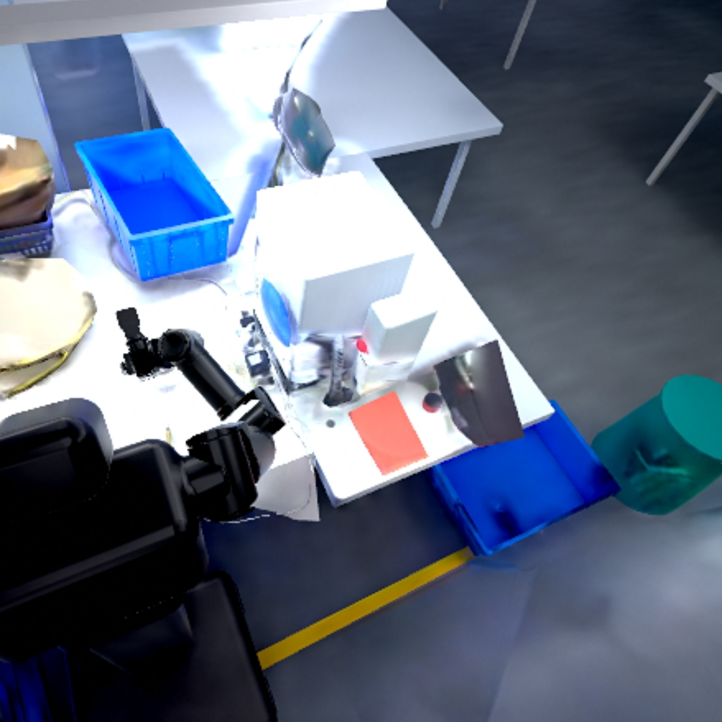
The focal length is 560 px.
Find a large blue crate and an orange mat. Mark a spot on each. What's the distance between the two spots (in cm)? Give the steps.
Large blue crate: pixel (160, 234), depth ≈ 155.8 cm
Orange mat: pixel (387, 444), depth ≈ 147.0 cm
Offset in the image plane ≈ 84.0 cm
Depth offset = 155.8 - 147.0 = 8.8 cm
Distance = √(offset in the image plane² + depth offset²) = √(84.0² + 8.8²) = 84.5 cm
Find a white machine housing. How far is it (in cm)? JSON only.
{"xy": [303, 267], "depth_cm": 117.7}
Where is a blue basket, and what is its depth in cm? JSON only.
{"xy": [38, 240], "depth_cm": 169.1}
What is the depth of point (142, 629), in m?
1.070
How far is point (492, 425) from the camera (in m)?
1.496
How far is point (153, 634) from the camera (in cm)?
114.7
